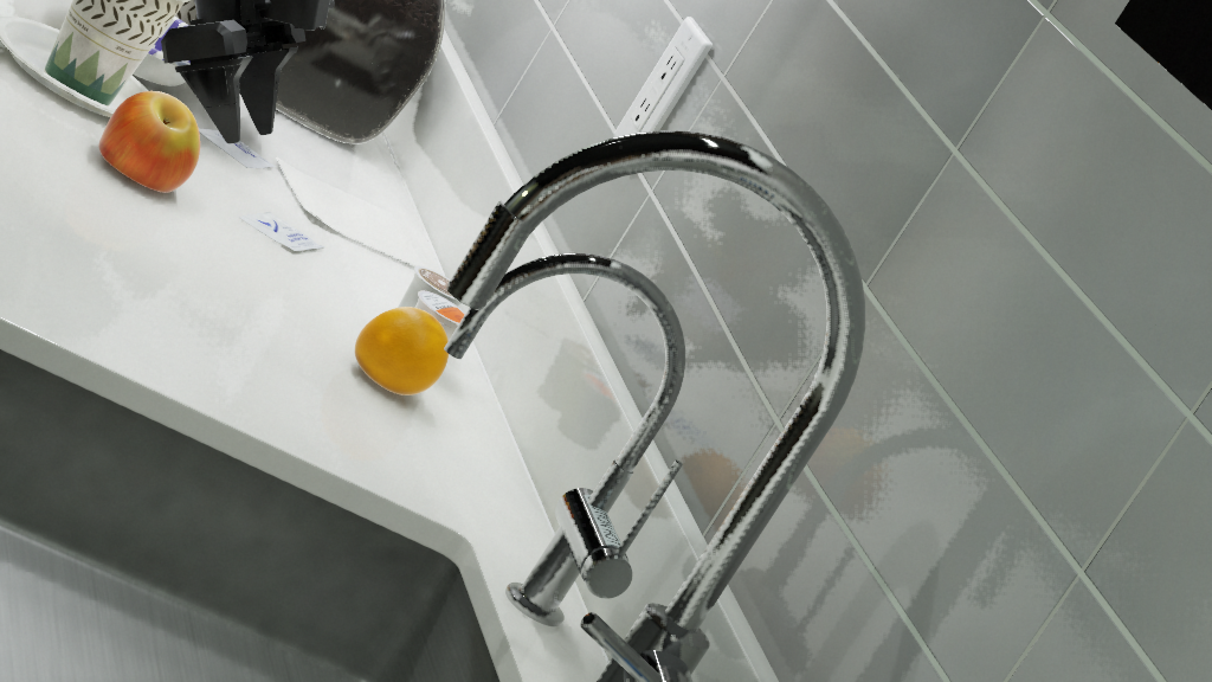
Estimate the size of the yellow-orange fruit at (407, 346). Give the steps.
Physical size ≈ 6.5 cm
Edges: (373, 381), (436, 318)
Apparent size = √((436 − 373)² + (381 − 318)²) = 89 px
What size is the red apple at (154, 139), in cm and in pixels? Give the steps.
Physical size ≈ 7.4 cm
Edges: (110, 117), (197, 160)
Apparent size = √((197 − 110)² + (160 − 117)²) = 97 px
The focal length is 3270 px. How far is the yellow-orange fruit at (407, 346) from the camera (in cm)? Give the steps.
Distance from the camera = focal length × physical size ÷ apparent size = 3270 × 6.5 ÷ 89 = 238.8 cm
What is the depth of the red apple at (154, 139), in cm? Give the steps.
Distance from the camera = focal length × physical size ÷ apparent size = 3270 × 7.4 ÷ 97 = 249.5 cm
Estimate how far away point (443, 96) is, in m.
2.978
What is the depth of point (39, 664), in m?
2.003
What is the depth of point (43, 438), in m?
2.139
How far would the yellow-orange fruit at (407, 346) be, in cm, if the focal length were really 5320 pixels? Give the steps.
Distance from the camera = focal length × physical size ÷ apparent size = 5320 × 6.5 ÷ 89 = 388.5 cm
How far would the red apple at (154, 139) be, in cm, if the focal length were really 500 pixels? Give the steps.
Distance from the camera = focal length × physical size ÷ apparent size = 500 × 7.4 ÷ 97 = 38.1 cm
